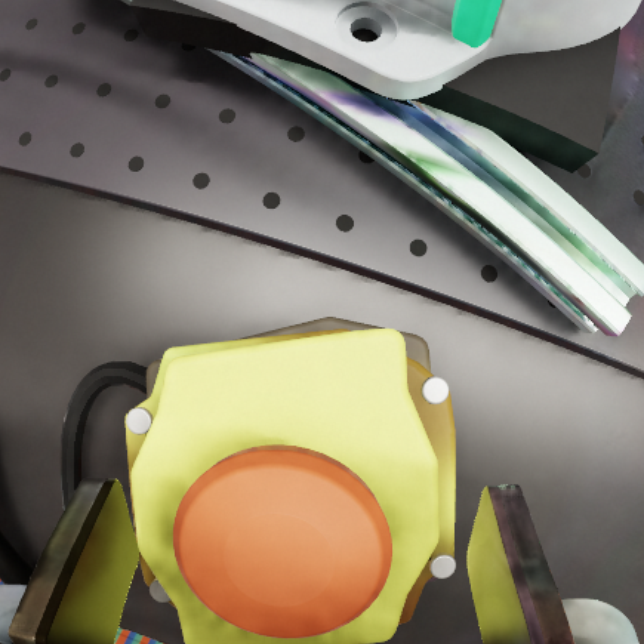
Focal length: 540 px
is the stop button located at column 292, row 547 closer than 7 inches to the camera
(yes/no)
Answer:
yes
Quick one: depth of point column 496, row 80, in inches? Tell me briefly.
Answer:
The camera is 5.4 inches from point column 496, row 80.
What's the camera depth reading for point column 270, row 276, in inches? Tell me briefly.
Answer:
The depth is 7.3 inches.
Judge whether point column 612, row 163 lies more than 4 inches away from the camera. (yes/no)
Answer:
yes
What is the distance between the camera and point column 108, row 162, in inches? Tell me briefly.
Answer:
Roughly 6.9 inches from the viewpoint.
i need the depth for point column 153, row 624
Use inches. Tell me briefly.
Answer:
Around 7.0 inches.
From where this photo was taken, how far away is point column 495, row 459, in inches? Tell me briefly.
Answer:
Maybe 7.2 inches.
